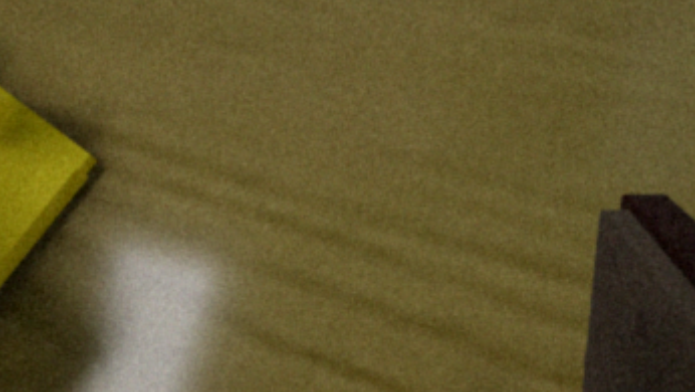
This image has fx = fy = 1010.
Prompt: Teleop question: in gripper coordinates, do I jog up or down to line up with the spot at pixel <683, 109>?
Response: down

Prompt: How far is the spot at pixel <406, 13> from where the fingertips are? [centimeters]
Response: ~16.2 centimeters

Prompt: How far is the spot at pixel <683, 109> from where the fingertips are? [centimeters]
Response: ~16.4 centimeters

